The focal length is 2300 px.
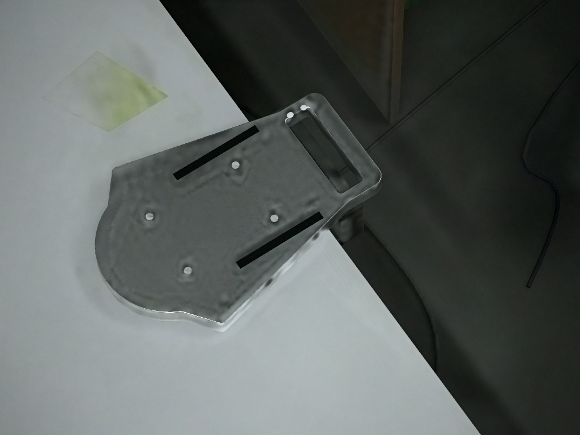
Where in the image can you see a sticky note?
(96, 81)

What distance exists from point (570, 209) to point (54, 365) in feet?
3.495

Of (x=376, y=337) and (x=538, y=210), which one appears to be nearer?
(x=376, y=337)

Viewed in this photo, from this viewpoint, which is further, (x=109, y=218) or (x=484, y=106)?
(x=484, y=106)

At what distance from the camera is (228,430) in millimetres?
2136

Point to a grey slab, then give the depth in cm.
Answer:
[161,246], 219.3 cm

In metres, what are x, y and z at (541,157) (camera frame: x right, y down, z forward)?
(0.335, -0.080, 3.073)

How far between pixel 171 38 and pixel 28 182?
21.0cm

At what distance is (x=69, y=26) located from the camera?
232.1 cm

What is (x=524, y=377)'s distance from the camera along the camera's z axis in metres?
2.941

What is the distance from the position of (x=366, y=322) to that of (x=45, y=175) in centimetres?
34.9

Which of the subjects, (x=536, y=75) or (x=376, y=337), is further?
(x=536, y=75)

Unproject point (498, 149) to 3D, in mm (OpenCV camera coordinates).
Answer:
(279, -90, 3079)

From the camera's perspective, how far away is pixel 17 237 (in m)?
2.224

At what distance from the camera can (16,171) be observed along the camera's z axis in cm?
225.3

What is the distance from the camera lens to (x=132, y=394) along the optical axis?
2153 mm

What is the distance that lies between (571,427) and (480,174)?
1.221ft

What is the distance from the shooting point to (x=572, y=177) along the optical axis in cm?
306.0

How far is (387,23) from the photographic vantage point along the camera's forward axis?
2.874m
